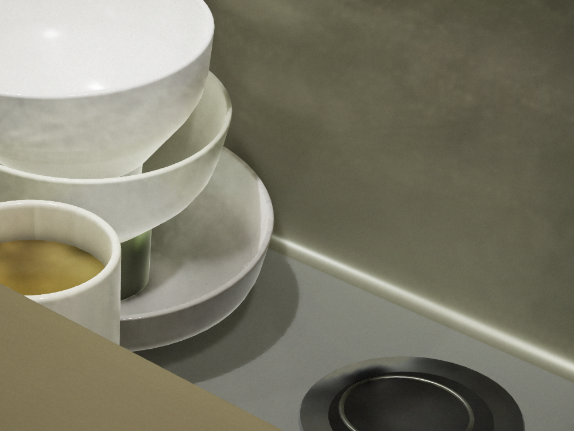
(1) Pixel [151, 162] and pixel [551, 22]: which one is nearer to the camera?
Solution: pixel [551, 22]
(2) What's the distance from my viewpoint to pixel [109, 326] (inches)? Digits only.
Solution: 28.7
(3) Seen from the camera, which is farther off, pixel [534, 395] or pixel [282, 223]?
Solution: pixel [282, 223]
